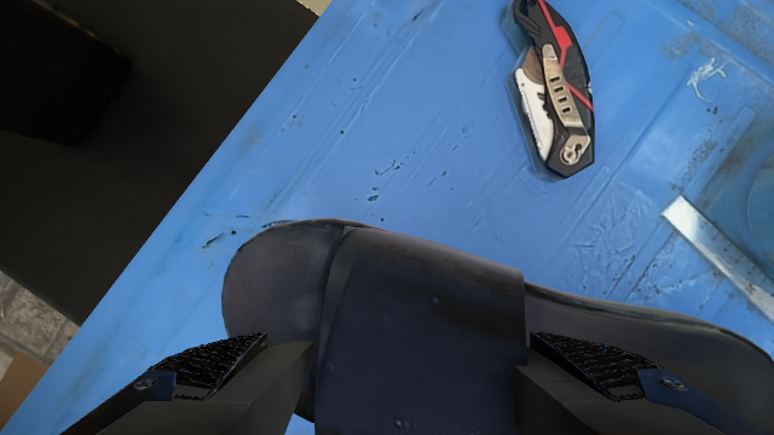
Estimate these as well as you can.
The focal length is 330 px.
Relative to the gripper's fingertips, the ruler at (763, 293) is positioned 242 millimeters right, 9 millimeters up and 59 millimeters forward.
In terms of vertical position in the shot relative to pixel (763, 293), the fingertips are further down.
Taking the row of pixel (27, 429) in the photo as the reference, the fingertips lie above it.
